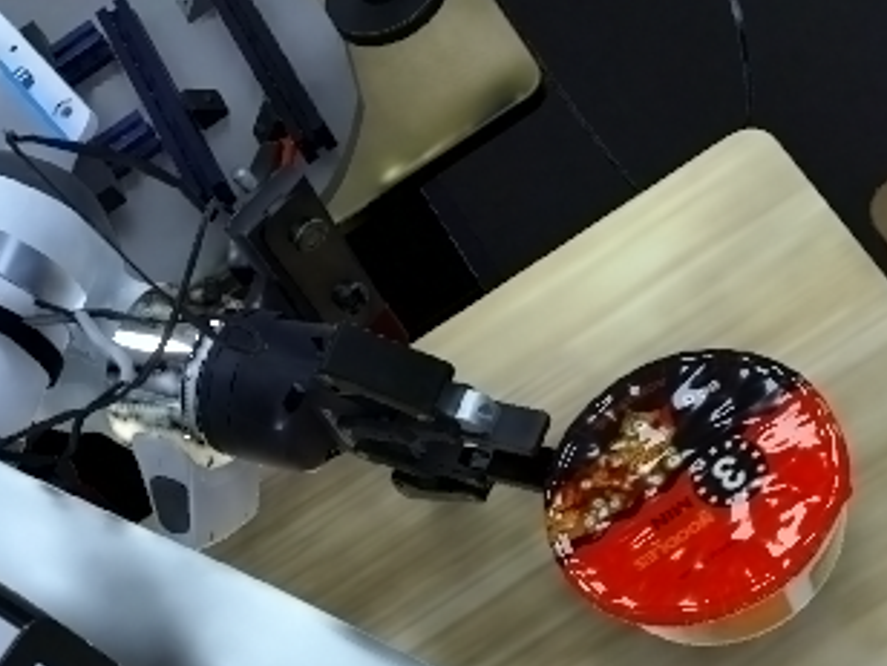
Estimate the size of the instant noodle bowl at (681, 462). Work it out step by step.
True size ≈ 14.2 cm
Edge pixels: (545, 497), (849, 497)
Size in pixels = 849 − 545 = 304 px
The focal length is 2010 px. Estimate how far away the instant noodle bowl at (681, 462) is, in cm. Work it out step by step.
Distance = focal length × true size ÷ size in pixels = 2010 × 14.2 ÷ 304 = 93.9 cm
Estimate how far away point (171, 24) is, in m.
1.324
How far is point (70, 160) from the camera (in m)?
1.255
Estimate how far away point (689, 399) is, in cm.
93.7
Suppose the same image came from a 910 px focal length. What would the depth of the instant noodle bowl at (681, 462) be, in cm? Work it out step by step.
Distance = focal length × true size ÷ size in pixels = 910 × 14.2 ÷ 304 = 42.5 cm
